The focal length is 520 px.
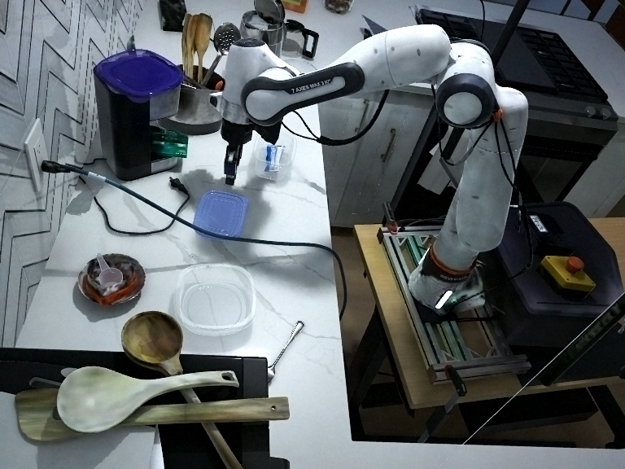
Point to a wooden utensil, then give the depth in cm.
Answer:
(161, 337), 67.8 cm

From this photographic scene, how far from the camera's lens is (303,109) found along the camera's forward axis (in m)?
1.706

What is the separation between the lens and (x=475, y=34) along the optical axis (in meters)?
2.331

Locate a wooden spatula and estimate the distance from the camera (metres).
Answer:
(238, 410), 0.615 metres

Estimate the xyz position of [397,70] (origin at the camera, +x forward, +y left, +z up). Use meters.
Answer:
(1.006, -0.163, 0.315)

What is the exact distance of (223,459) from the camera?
23.31 inches

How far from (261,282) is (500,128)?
1.991 feet

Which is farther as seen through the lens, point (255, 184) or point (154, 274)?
point (255, 184)

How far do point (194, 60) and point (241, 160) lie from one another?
523 mm

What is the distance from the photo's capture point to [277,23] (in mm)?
1564

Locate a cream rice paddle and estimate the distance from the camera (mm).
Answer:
(90, 399), 583 mm

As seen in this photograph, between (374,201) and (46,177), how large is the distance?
160.6 cm

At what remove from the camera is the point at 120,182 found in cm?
131.8

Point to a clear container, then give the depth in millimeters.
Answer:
[203,308], 1117 millimeters

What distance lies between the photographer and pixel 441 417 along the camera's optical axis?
1334 mm

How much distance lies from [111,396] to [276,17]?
1269mm

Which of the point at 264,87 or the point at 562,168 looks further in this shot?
the point at 562,168

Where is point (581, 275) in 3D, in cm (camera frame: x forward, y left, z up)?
(132.9, -68.2, -10.4)

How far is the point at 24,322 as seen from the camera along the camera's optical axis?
1.016 meters

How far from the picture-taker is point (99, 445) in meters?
0.566

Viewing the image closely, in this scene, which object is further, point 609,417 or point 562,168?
point 562,168
